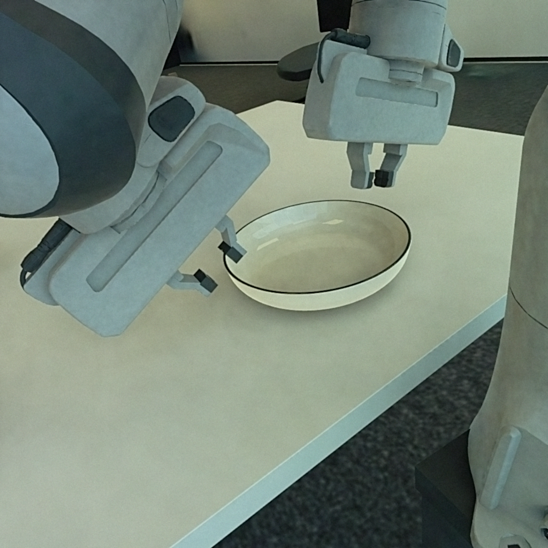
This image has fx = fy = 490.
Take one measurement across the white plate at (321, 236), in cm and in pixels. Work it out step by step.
Actual size: about 17.8 cm
Edges: (225, 268), (411, 242)
Size in pixels = sqrt((411 - 225)^2 + (268 - 242)^2) = 188 px
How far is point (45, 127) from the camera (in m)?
0.169
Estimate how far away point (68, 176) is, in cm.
18.5
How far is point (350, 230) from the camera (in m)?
0.533
